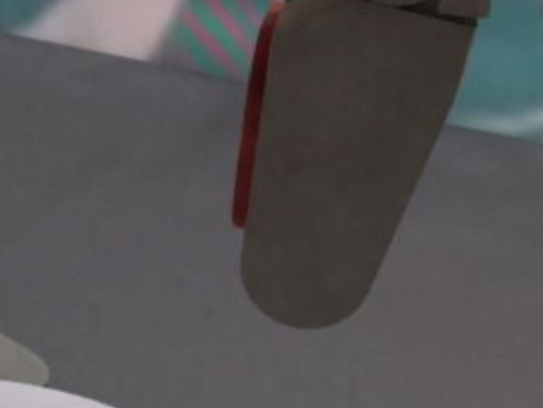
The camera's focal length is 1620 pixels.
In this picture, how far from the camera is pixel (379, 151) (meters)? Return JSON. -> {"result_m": 0.225}
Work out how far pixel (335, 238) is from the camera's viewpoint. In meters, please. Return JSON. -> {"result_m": 0.230}
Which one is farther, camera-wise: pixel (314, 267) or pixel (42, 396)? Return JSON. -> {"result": "pixel (42, 396)"}
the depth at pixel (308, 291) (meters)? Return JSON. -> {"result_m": 0.234}
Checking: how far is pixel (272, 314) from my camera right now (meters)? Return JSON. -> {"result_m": 0.236}
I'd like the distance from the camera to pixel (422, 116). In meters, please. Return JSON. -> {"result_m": 0.222}
